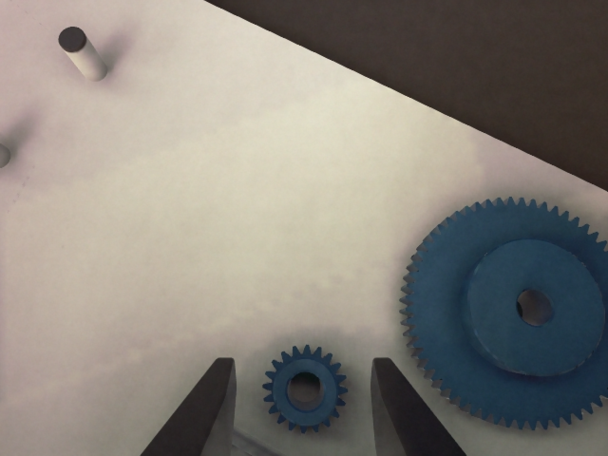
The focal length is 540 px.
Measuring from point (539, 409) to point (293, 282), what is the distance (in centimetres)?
7.3

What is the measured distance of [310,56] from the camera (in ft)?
0.565

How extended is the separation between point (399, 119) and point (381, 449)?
0.316ft

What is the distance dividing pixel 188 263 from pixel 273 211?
2.9cm

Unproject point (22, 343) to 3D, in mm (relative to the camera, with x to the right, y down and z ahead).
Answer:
(-79, 32, 153)

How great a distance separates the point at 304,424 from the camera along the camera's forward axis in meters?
0.129

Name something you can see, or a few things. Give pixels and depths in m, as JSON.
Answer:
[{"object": "small blue gear", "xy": [319, 366], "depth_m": 0.131}]

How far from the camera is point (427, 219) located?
0.161 meters

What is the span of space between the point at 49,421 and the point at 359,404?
85mm

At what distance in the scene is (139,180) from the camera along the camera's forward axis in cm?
16.3

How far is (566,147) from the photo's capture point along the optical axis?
17.3cm

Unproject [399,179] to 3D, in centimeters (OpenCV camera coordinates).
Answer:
(2.9, -1.5, 16.3)

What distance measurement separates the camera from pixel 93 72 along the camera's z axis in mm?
165

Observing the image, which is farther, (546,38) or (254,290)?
(546,38)

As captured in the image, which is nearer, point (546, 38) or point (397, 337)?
point (397, 337)

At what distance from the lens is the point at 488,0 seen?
0.605 feet

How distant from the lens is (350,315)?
154mm
